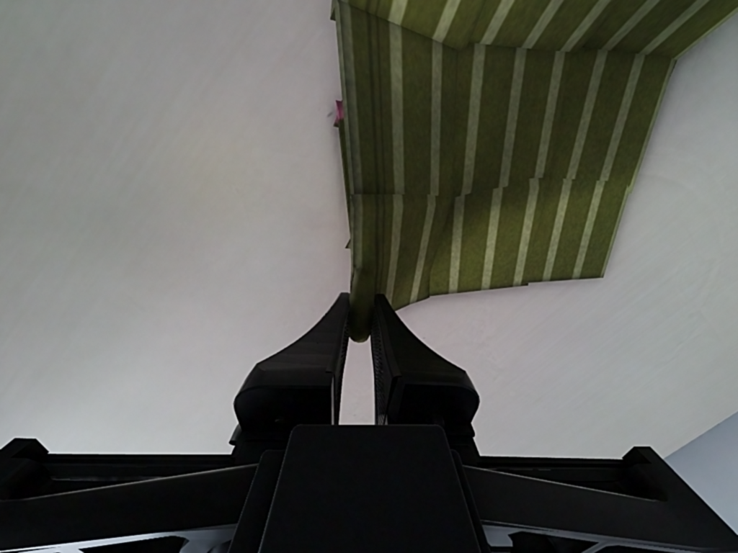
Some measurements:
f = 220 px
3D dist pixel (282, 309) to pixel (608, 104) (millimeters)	263
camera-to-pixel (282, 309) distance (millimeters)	174
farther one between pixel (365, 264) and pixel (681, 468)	pixel (681, 468)
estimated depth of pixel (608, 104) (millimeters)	141
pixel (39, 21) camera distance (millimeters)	118
